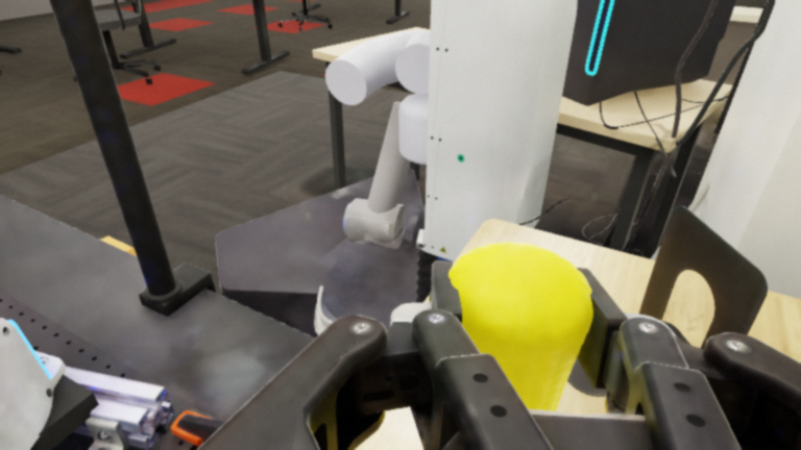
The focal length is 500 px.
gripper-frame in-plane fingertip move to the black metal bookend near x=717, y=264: 21.5 centimeters right, then 8.9 centimeters down
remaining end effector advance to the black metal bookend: 22.5 centimeters
